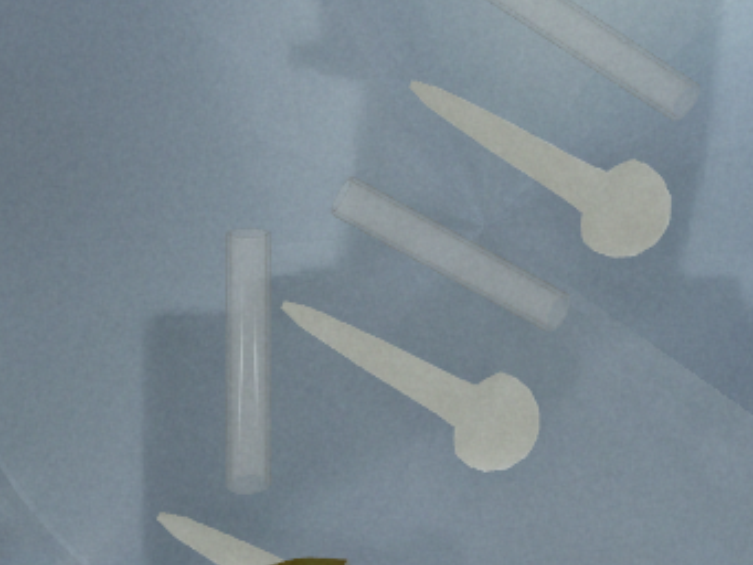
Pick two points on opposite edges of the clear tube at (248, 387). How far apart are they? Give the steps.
Physical span ≈ 4.2 cm
Opposite edges: (248, 227), (248, 494)
Span in pixels = 494 − 227 = 267 px
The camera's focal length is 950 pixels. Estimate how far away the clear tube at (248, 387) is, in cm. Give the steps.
Depth = focal length × physical span / span in pixels = 950 × 4.2 / 267 = 14.9 cm
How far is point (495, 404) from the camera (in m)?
0.15
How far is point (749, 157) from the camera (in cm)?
16.2
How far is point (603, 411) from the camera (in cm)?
16.6
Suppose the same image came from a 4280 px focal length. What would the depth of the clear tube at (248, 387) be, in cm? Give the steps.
Depth = focal length × physical span / span in pixels = 4280 × 4.2 / 267 = 67.3 cm
